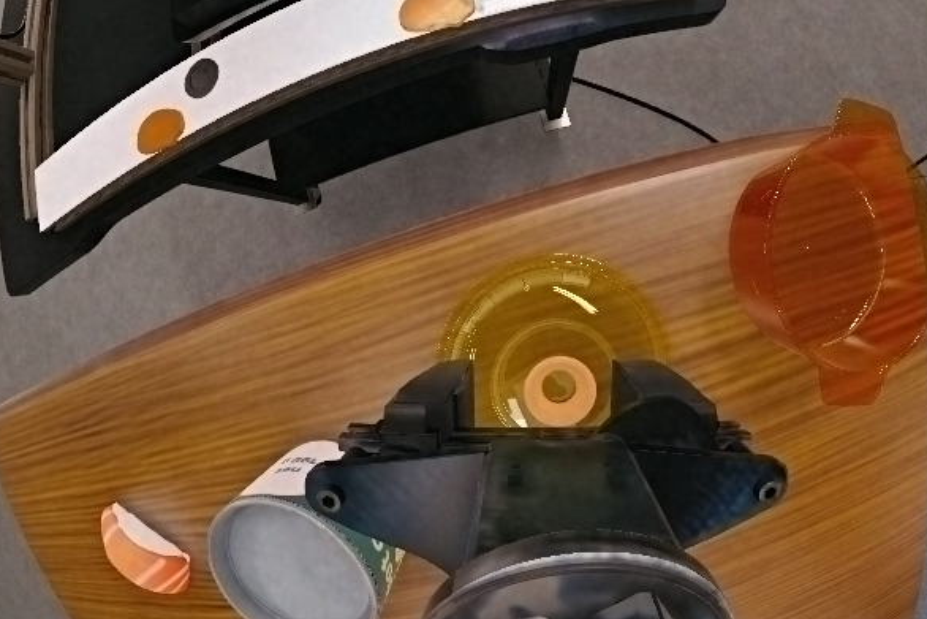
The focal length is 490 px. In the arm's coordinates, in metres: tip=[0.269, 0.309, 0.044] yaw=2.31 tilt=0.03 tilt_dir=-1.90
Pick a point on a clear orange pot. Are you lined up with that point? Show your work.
Clear orange pot: pixel (836, 249)
Going straight down, the gripper lands at: (543, 390)
Offset right in the picture ~ 0.121 m
Offset up in the picture ~ 0.052 m
Picture right, in the arm's axes = (cos(yaw), sin(yaw)) = (cos(2.31), sin(2.31)) = (-0.674, 0.739)
Picture up, in the arm's axes = (-sin(yaw), cos(yaw)) = (-0.739, -0.674)
Move = offset right * picture right + offset up * picture up = 0.121 * (-0.674, 0.739) + 0.052 * (-0.739, -0.674) = (-0.120, 0.054) m
New position = tip + move = (0.269, 0.309) + (-0.120, 0.054) = (0.149, 0.363) m
Distance to move = sqrt((-0.120)**2 + 0.054**2) = 0.132 m
Lined up (within 0.02 m)? 0.132 >= 0.02, so no
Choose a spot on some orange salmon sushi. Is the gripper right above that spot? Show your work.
Orange salmon sushi: pixel (170, 564)
Going straight down, the gripper lands at: (543, 390)
Offset right in the picture ~ -0.186 m
Offset up in the picture ~ -0.103 m
Picture right, in the arm's axes = (cos(yaw), sin(yaw)) = (cos(2.31), sin(2.31)) = (-0.674, 0.739)
Picture up, in the arm's axes = (-sin(yaw), cos(yaw)) = (-0.739, -0.674)
Move = offset right * picture right + offset up * picture up = -0.186 * (-0.674, 0.739) + (-0.103) * (-0.739, -0.674) = (0.201, -0.068) m
New position = tip + move = (0.269, 0.309) + (0.201, -0.068) = (0.470, 0.241) m
Distance to move = sqrt(0.201**2 + (-0.068)**2) = 0.212 m
Lined up (within 0.02 m)? 0.212 >= 0.02, so no
